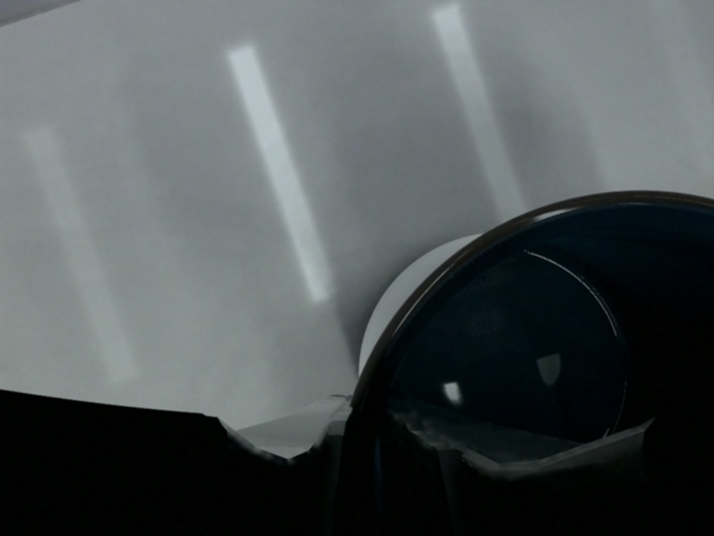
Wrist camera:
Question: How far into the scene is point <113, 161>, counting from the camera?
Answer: Roughly 15.4 cm.

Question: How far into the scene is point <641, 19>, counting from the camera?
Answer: Roughly 15.6 cm.

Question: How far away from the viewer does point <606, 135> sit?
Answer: Roughly 15.7 cm.

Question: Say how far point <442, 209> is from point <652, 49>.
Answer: Roughly 8.3 cm.

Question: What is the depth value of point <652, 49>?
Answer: Roughly 15.6 cm.

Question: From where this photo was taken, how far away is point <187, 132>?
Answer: Roughly 15.5 cm.

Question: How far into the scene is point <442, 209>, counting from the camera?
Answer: Roughly 15.6 cm.

